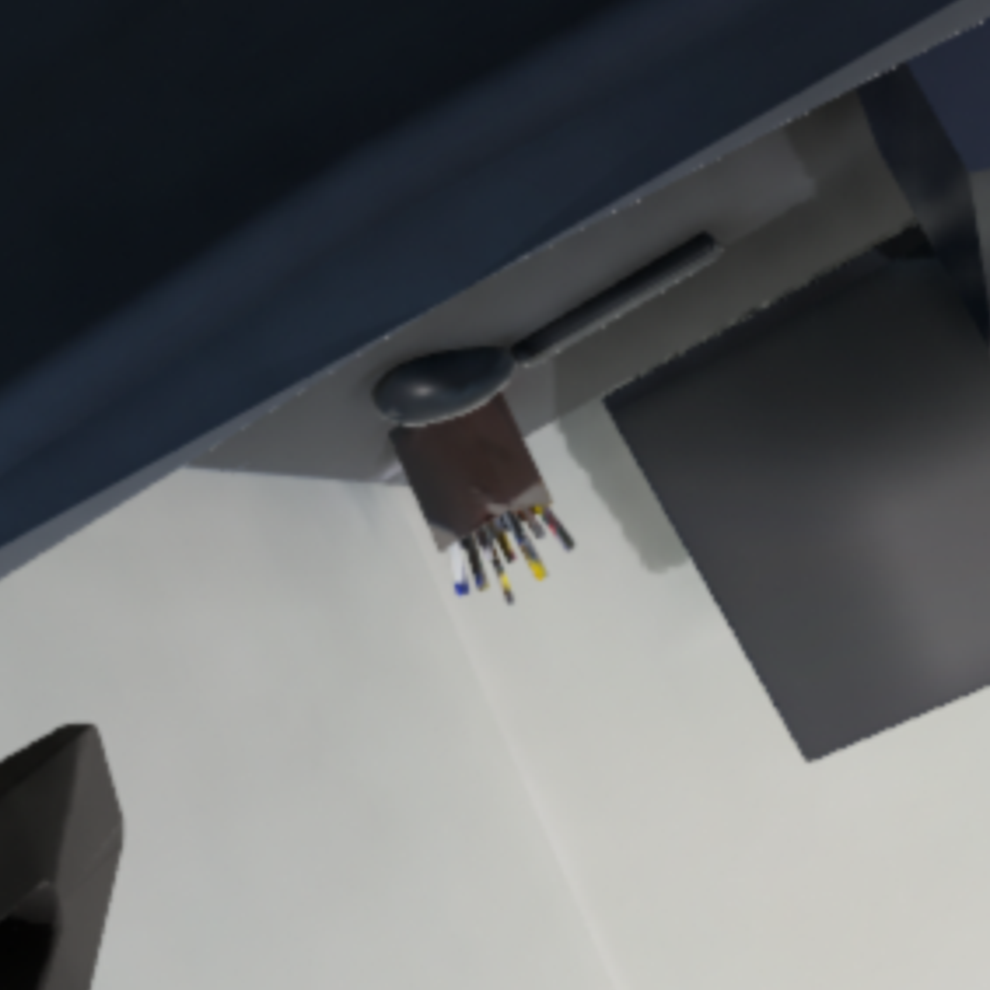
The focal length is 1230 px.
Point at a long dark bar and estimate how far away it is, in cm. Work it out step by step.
Position in the image: (557, 334)
Endpoints: (514, 359), (716, 241)
Size in the image = √((716 − 514)² + (359 − 241)²) = 234 px
Actual size ≈ 16.9 cm
Distance from the camera = focal length × actual size ÷ size in the image = 1230 × 16.9 ÷ 234 = 88.8 cm
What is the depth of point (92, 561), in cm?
79.1
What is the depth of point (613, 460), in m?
1.163
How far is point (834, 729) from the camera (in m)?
0.927
